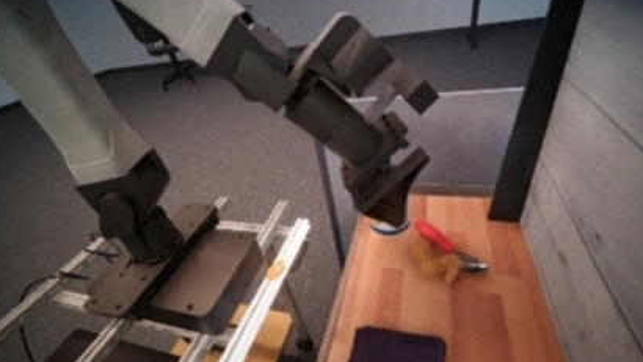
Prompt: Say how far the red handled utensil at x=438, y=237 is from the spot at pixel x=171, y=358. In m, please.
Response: 0.450 m

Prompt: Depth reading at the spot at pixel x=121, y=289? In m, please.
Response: 0.380 m

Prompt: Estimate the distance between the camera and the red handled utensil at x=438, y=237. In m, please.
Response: 0.424 m

